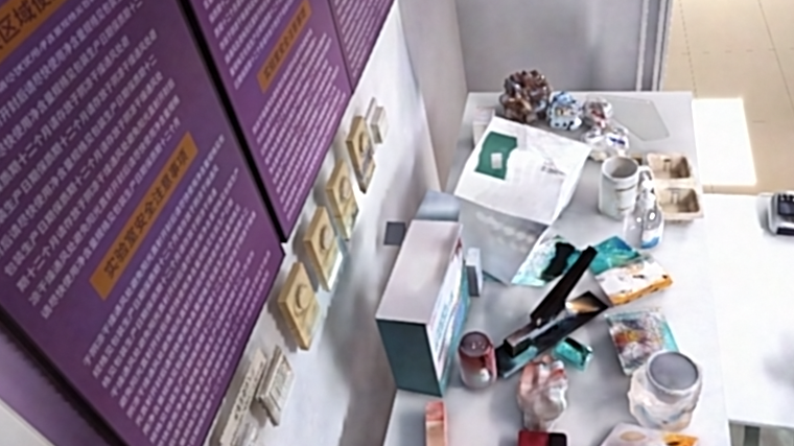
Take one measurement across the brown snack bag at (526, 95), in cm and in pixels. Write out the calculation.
Real size ≈ 14.3 cm
Endpoints: (518, 122), (534, 70)
Size in the image = sqrt((534 - 518)^2 + (122 - 70)^2) = 54 px
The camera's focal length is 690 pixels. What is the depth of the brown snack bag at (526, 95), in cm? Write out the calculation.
Depth = focal length * real size / size in the image = 690 * 14.3 / 54 = 182.7 cm
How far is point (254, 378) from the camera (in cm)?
98.6
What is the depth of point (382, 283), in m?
1.72
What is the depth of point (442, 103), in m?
2.42
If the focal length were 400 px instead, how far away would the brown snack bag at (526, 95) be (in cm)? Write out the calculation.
Depth = focal length * real size / size in the image = 400 * 14.3 / 54 = 105.9 cm
